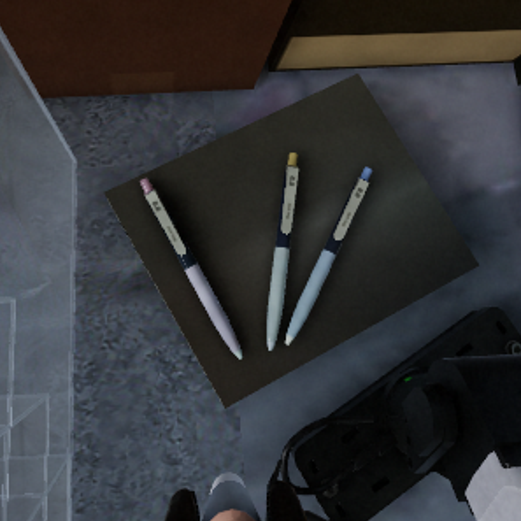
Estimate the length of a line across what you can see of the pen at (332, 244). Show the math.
Real span ≈ 14.4 cm
Edge pixels: (287, 343), (368, 168)
Apparent span = sqrt((368 - 287)^2 + (343 - 168)^2) = 193 px
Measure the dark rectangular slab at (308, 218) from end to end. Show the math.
Real span ≈ 22.0 cm
Edge pixels: (164, 300), (413, 160)
Apparent span = sqrt((413 - 164)^2 + (300 - 160)^2) = 286 px
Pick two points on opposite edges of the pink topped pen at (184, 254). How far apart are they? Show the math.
Real span ≈ 14.4 cm
Edge pixels: (143, 179), (240, 357)
Apparent span = sqrt((240 - 143)^2 + (357 - 179)^2) = 203 px
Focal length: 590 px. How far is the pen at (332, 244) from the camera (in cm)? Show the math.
Distance from the camera = focal length * real span / apparent span = 590 * 14.4 / 193 = 44.0 cm
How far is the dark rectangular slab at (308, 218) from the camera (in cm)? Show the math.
Distance from the camera = focal length * real span / apparent span = 590 * 22.0 / 286 = 45.4 cm
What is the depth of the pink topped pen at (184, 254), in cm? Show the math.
Distance from the camera = focal length * real span / apparent span = 590 * 14.4 / 203 = 41.9 cm
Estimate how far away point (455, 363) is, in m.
0.334
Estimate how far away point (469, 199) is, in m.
0.505
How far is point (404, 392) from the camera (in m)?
0.418
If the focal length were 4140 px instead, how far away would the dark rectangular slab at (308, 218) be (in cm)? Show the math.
Distance from the camera = focal length * real span / apparent span = 4140 * 22.0 / 286 = 318.5 cm
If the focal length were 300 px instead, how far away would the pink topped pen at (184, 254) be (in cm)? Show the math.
Distance from the camera = focal length * real span / apparent span = 300 * 14.4 / 203 = 21.3 cm
